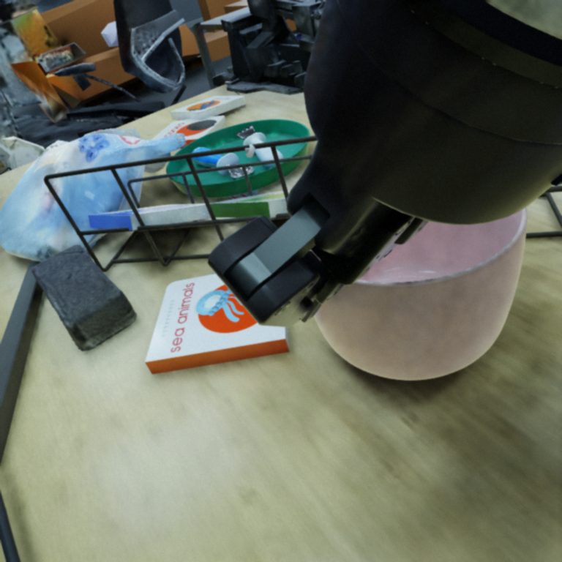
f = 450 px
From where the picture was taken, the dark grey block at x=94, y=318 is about 351 mm away.
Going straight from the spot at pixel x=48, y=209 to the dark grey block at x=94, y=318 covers 160 mm.
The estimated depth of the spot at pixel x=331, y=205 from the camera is 124 mm.
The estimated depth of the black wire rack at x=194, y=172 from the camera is 346 mm.
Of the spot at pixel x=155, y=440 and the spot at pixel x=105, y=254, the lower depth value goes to the spot at pixel x=155, y=440.
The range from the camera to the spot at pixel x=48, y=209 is 446 mm.
